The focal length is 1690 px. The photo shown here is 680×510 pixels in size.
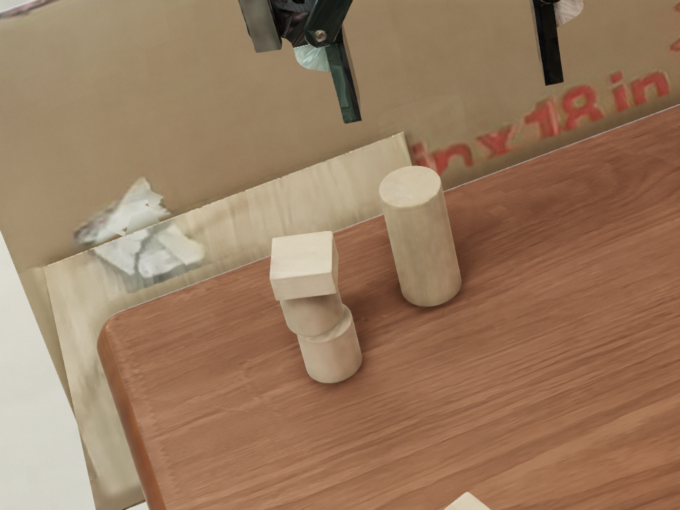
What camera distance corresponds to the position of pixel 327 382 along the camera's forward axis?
0.83m

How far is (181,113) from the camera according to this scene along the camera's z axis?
2.924 feet

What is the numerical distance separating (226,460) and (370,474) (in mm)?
72

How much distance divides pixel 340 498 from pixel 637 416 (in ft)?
0.47

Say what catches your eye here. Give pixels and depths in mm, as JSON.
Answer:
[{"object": "wooden cylinder", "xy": [429, 244], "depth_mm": 841}, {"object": "block", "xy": [307, 255], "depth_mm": 794}]

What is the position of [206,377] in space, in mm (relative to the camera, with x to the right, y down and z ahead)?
(-67, 62, 855)

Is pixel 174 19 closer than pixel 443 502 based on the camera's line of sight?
No

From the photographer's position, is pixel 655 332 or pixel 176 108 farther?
pixel 176 108

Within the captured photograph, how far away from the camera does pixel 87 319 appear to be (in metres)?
0.92

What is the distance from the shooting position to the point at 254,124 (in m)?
0.90

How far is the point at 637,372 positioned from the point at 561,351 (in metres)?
0.04

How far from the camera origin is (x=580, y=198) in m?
0.90

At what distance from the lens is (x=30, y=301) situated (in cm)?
91.2

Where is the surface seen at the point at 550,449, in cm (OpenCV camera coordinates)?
(9.7, 9.0, 77.7)

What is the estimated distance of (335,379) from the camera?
0.83 metres

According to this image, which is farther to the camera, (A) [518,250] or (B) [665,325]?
(A) [518,250]

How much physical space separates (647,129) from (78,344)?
13.15 inches

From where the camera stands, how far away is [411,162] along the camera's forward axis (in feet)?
3.08
